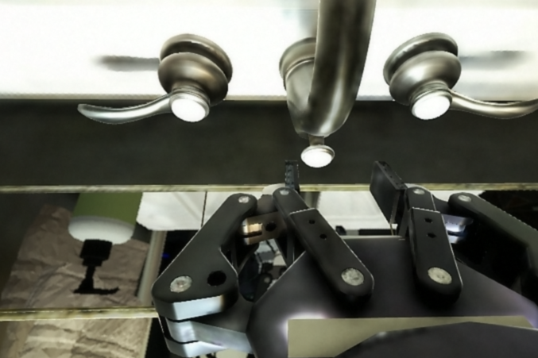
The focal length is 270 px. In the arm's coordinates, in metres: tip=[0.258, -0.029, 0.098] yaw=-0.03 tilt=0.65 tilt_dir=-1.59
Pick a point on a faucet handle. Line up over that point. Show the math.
Faucet handle: at (183, 98)
Going straight down, the gripper lands at: (330, 133)
Gap right in the image ≈ -0.112 m
Gap up in the image ≈ -0.014 m (measured parallel to the ground, though from here the point appears above the landing spot)
Image right, in the arm's axes = (cos(yaw), sin(yaw)) = (cos(-0.03), sin(-0.03)) = (1.000, -0.030)
Image up, in the arm's axes = (-sin(yaw), cos(yaw)) = (0.030, 1.000)
Move = gap right × image right + gap up × image up = -0.112 × (1.000, -0.030) + (-0.014) × (0.030, 1.000) = (-0.112, -0.011) m
Target = tip + move = (0.258, -0.029) + (-0.112, -0.011) = (0.146, -0.040) m
Length of the move = √((-0.112)² + (-0.011)²) = 0.113 m
Lined up before moving (within 0.02 m)? 0.113 ≥ 0.02, so no
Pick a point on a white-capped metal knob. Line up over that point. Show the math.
White-capped metal knob: at (317, 151)
Going straight down, the gripper lands at: (330, 133)
Gap right in the image ≈ -0.005 m
Gap up in the image ≈ -0.026 m
Image right, in the arm's axes = (cos(yaw), sin(yaw)) = (cos(-0.03), sin(-0.03)) = (1.000, -0.030)
Image up, in the arm's axes = (-sin(yaw), cos(yaw)) = (0.030, 1.000)
Move = gap right × image right + gap up × image up = -0.005 × (1.000, -0.030) + (-0.026) × (0.030, 1.000) = (-0.006, -0.026) m
Target = tip + move = (0.258, -0.029) + (-0.006, -0.026) = (0.252, -0.055) m
Length of the move = √((-0.006)² + (-0.026)²) = 0.027 m
Lined up before moving (within 0.02 m)? 0.027 ≥ 0.02, so no
